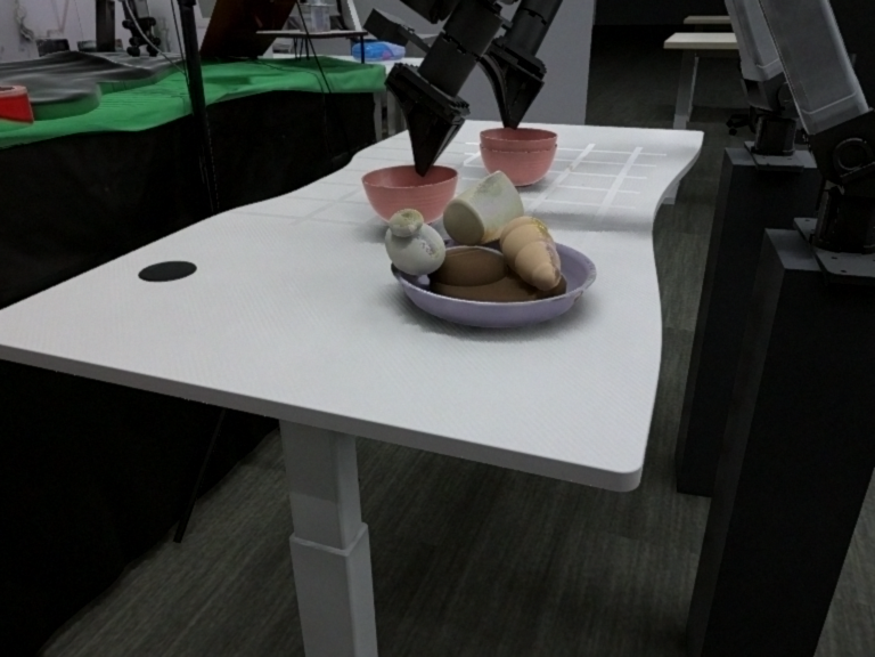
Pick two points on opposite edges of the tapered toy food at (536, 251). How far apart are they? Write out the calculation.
Real span ≈ 4.6 cm
Opposite edges: (509, 265), (554, 243)
Span in the image = √((554 - 509)² + (265 - 243)²) = 50 px
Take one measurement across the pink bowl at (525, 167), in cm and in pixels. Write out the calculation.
Real span ≈ 9.8 cm
Opposite edges: (484, 165), (551, 165)
Span in the image = 551 - 484 = 67 px
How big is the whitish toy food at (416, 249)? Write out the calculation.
Real span ≈ 6.1 cm
Opposite edges: (389, 219), (434, 270)
Span in the image = √((434 - 389)² + (270 - 219)²) = 68 px
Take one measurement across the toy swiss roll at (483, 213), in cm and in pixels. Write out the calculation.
Real span ≈ 8.7 cm
Opposite edges: (449, 236), (517, 191)
Span in the image = √((517 - 449)² + (236 - 191)²) = 82 px
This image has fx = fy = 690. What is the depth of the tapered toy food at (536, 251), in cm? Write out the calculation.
Distance = focal length · real span / span in the image = 690 · 4.6 / 50 = 63.5 cm
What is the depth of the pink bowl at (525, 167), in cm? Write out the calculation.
Distance = focal length · real span / span in the image = 690 · 9.8 / 67 = 100.9 cm
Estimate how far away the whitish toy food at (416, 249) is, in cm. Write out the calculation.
Distance = focal length · real span / span in the image = 690 · 6.1 / 68 = 61.9 cm
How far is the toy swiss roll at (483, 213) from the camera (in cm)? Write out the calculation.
Distance = focal length · real span / span in the image = 690 · 8.7 / 82 = 73.2 cm
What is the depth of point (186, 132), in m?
1.26
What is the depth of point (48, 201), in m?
1.02
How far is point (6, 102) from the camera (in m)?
0.96
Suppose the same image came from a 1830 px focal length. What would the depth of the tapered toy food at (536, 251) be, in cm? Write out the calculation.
Distance = focal length · real span / span in the image = 1830 · 4.6 / 50 = 168.4 cm
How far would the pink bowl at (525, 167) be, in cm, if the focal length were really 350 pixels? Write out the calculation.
Distance = focal length · real span / span in the image = 350 · 9.8 / 67 = 51.2 cm
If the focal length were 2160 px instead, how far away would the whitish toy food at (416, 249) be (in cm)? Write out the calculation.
Distance = focal length · real span / span in the image = 2160 · 6.1 / 68 = 193.8 cm
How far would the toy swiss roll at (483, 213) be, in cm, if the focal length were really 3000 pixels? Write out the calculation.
Distance = focal length · real span / span in the image = 3000 · 8.7 / 82 = 318.3 cm
